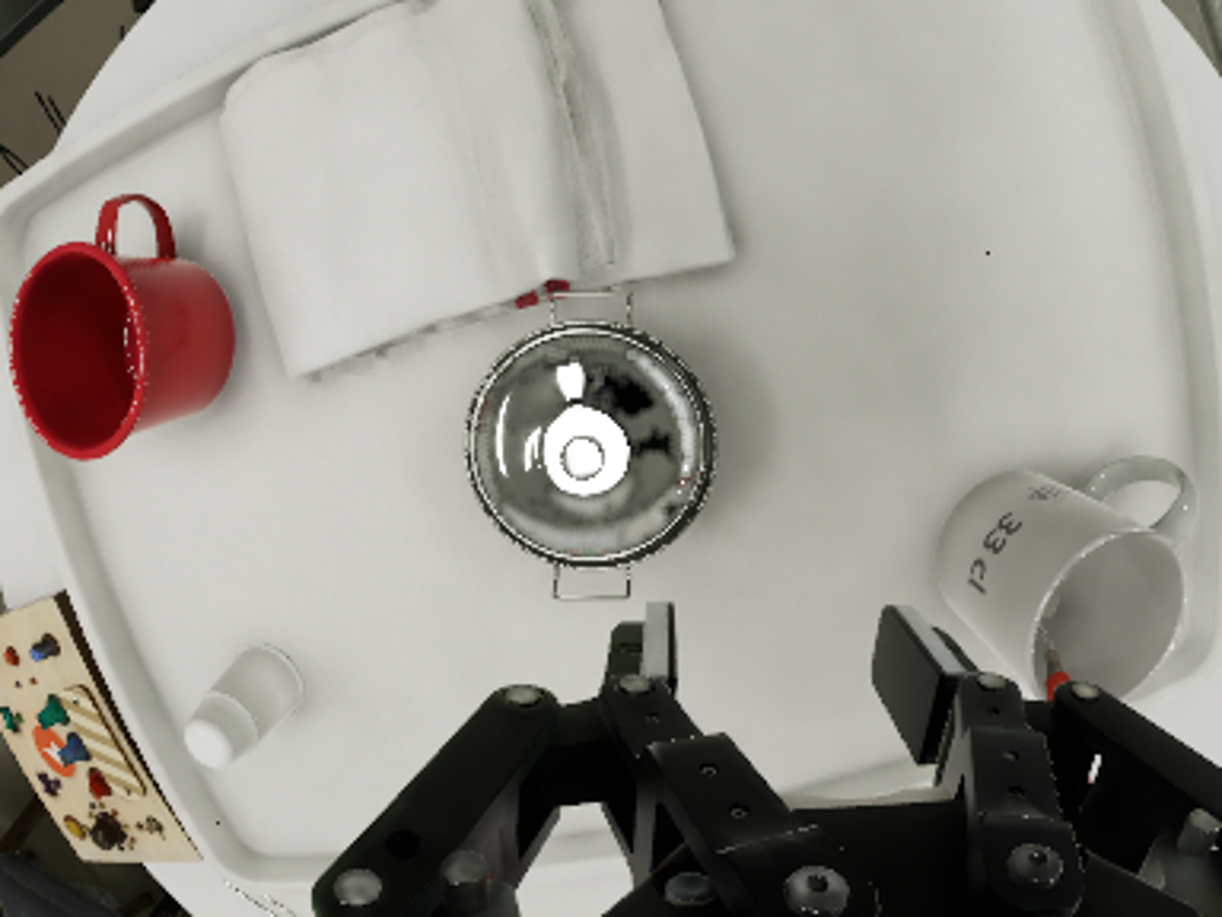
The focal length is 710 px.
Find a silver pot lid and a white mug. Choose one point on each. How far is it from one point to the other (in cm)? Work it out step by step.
Silver pot lid: at (583, 460), depth ≈ 25.6 cm
White mug: at (1128, 558), depth ≈ 26.4 cm
Difference across the image ≈ 24.2 cm
Depth difference = 26.4 - 25.6 = 0.8 cm
Total distance = √(difference across the image² + depth difference²) = √(24.2² + 0.8²) = 24.2 cm
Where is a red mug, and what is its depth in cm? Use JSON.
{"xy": [163, 332], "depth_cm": 24.0}
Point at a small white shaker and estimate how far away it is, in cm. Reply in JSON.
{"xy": [246, 686], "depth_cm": 29.6}
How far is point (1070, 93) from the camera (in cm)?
28.1
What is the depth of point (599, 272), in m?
0.290
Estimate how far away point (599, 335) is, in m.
0.267
